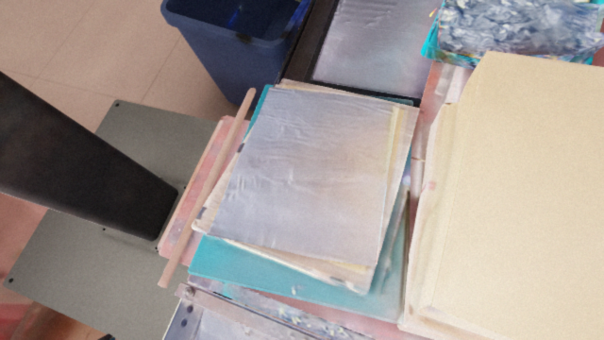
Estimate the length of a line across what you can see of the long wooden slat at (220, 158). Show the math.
True size ≈ 32.9 cm
Endpoints: (161, 287), (253, 87)
Size in the image = √((253 − 161)² + (287 − 87)²) = 220 px
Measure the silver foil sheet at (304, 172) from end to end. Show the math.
True size ≈ 19.8 cm
Endpoints: (236, 161), (385, 185)
Size in the image = √((385 − 236)² + (185 − 161)²) = 151 px
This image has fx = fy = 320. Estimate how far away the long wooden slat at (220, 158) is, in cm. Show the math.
Distance from the camera = focal length × true size / size in the image = 320 × 32.9 / 220 = 47.9 cm
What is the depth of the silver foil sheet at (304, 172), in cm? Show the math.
Distance from the camera = focal length × true size / size in the image = 320 × 19.8 / 151 = 42.0 cm
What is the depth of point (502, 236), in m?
0.260
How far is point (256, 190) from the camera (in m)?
0.409
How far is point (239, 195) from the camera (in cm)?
40.7
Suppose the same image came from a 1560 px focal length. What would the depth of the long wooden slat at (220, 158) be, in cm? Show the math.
Distance from the camera = focal length × true size / size in the image = 1560 × 32.9 / 220 = 233.3 cm
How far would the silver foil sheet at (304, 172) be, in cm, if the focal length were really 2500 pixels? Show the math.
Distance from the camera = focal length × true size / size in the image = 2500 × 19.8 / 151 = 327.8 cm
